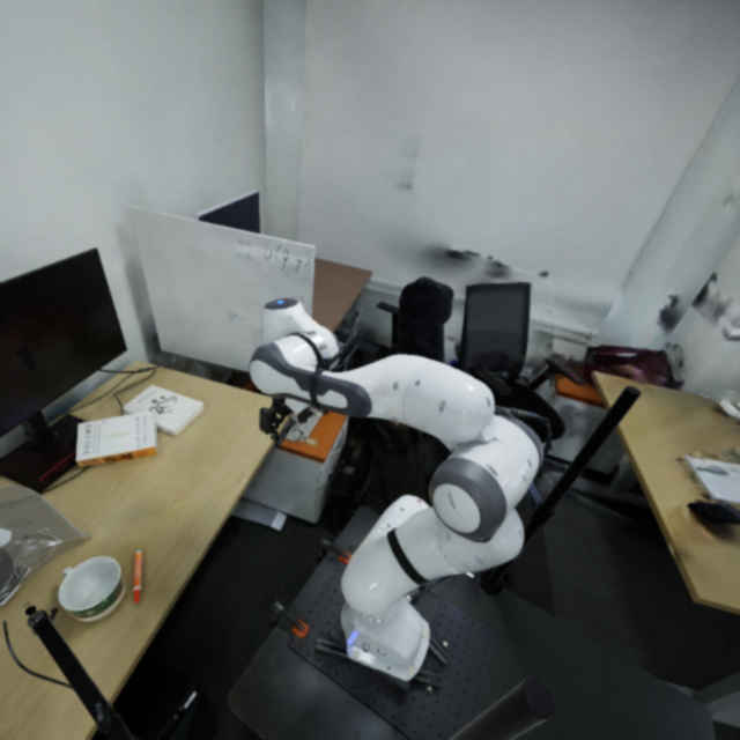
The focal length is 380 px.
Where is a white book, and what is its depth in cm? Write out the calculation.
Position in the image: (179, 409)
Opposite edges: (134, 398), (192, 420)
Apparent size = √((192 − 134)² + (420 − 398)²) = 62 px
Real size ≈ 23.8 cm
Depth = focal length × real size / apparent size = 380 × 23.8 / 62 = 145.9 cm
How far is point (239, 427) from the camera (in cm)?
143.1
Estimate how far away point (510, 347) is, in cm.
226.4
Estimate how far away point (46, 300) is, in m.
1.02
